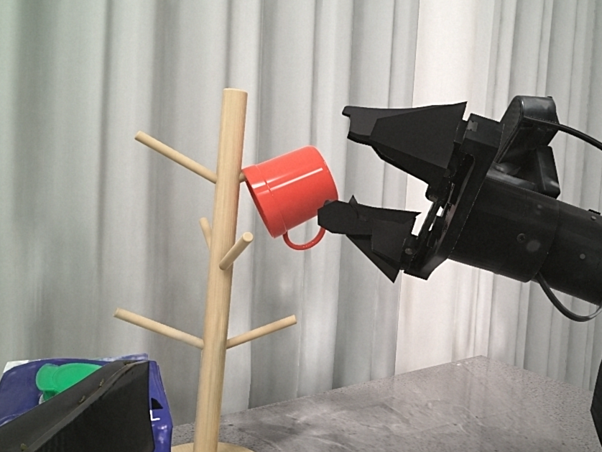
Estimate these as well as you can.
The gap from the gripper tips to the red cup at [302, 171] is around 410 millimetres.
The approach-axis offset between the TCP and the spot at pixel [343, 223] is 289 millimetres.
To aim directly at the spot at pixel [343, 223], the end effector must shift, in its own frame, down.
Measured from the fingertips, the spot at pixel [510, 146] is 295 millimetres away.
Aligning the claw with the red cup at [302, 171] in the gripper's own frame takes 59 millimetres left and 26 millimetres down.
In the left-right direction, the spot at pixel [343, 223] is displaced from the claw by 17 millimetres left.
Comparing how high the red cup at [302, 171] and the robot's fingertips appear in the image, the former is higher.
